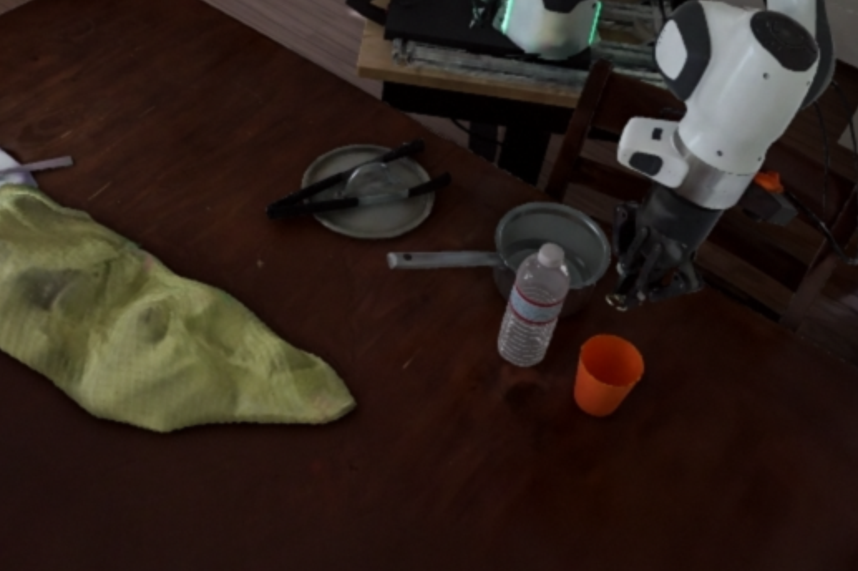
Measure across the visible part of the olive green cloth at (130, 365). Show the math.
Physical span ≈ 20.3 cm
Opposite edges: (100, 418), (181, 277)
Span in the image = √((181 - 100)² + (418 - 277)²) = 163 px
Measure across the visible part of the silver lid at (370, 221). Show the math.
Physical span ≈ 14.5 cm
Opposite edges: (331, 229), (429, 211)
Span in the image = √((429 - 331)² + (229 - 211)²) = 100 px
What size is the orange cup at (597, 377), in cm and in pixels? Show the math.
Physical span ≈ 9.8 cm
Opposite edges: (577, 403), (627, 342)
Span in the image = √((627 - 577)² + (403 - 342)²) = 79 px
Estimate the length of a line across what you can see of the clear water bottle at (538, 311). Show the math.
Physical span ≈ 6.2 cm
Opposite edges: (508, 302), (557, 318)
Span in the image = √((557 - 508)² + (318 - 302)²) = 52 px
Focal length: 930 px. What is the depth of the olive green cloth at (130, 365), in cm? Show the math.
Distance from the camera = focal length × physical span / span in the image = 930 × 20.3 / 163 = 115.8 cm
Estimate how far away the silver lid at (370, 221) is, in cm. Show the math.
Distance from the camera = focal length × physical span / span in the image = 930 × 14.5 / 100 = 134.8 cm
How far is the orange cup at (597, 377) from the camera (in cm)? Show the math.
Distance from the camera = focal length × physical span / span in the image = 930 × 9.8 / 79 = 115.4 cm
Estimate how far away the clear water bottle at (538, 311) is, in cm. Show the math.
Distance from the camera = focal length × physical span / span in the image = 930 × 6.2 / 52 = 110.9 cm
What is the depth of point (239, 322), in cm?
116.2
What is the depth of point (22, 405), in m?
1.056
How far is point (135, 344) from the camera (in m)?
1.059
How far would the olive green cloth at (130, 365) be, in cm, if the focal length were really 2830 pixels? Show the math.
Distance from the camera = focal length × physical span / span in the image = 2830 × 20.3 / 163 = 352.4 cm
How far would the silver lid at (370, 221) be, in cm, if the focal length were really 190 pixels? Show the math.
Distance from the camera = focal length × physical span / span in the image = 190 × 14.5 / 100 = 27.6 cm
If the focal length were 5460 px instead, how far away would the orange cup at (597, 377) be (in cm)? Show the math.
Distance from the camera = focal length × physical span / span in the image = 5460 × 9.8 / 79 = 677.3 cm
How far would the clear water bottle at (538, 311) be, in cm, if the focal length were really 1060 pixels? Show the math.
Distance from the camera = focal length × physical span / span in the image = 1060 × 6.2 / 52 = 126.4 cm
